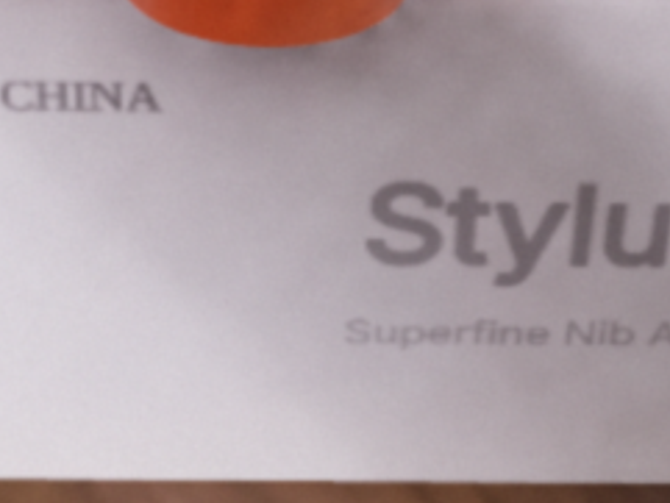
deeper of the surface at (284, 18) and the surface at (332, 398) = surface at (332, 398)
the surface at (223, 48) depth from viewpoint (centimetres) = 19.2
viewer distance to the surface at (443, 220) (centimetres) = 20.4
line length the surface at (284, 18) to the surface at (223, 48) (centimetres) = 1.5
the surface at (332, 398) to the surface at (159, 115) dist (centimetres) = 3.8
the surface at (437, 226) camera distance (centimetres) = 20.4
